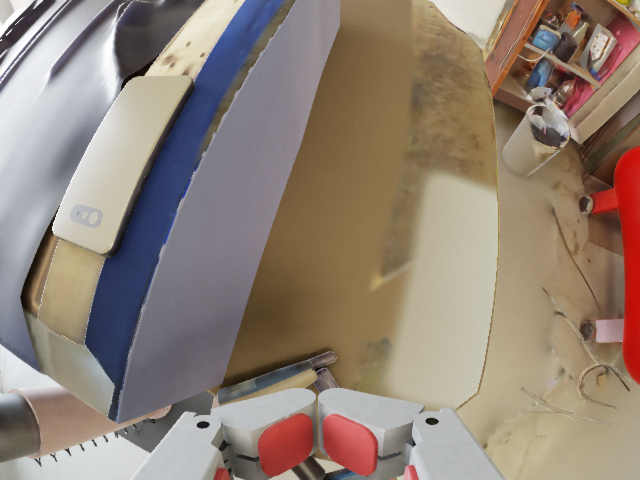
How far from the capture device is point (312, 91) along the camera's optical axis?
19.31 inches

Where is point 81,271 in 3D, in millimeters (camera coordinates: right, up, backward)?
(-184, -24, -185)

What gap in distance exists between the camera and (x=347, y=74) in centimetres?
54.1

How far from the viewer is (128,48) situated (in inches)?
10.17

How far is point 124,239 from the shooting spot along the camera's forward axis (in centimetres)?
19.1

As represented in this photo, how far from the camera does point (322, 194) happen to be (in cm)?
46.2

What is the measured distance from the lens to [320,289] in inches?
16.51

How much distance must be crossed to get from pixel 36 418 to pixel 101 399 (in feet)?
1.633

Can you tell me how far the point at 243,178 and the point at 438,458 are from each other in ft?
0.921

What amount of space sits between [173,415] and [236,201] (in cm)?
98.6

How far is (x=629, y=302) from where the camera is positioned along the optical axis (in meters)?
0.880

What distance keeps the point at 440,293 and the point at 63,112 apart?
55.9 cm

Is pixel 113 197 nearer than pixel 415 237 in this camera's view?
Yes

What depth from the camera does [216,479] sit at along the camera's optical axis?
0.078 meters

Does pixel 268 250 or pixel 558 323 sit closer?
pixel 268 250

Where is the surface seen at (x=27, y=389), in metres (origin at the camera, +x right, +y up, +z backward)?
(-0.624, -0.319, -0.379)

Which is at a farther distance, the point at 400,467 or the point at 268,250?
the point at 268,250
